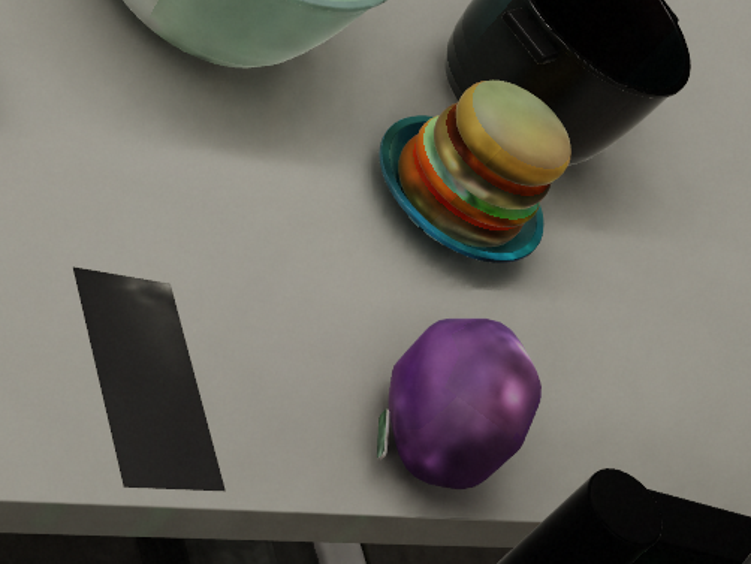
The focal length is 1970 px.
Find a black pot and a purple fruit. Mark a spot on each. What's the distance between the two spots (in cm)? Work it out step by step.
Black pot: at (597, 14), depth: about 112.3 cm
Purple fruit: at (460, 394), depth: about 84.4 cm
Offset in the image plane: about 20.6 cm
Depth offset = 112.3 - 84.4 = 27.9 cm
Total distance = sqrt(offset in the image plane^2 + depth offset^2) = sqrt(20.6^2 + 27.9^2) = 34.7 cm
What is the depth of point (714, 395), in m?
1.035
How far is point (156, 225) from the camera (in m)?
0.882
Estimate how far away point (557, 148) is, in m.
0.974
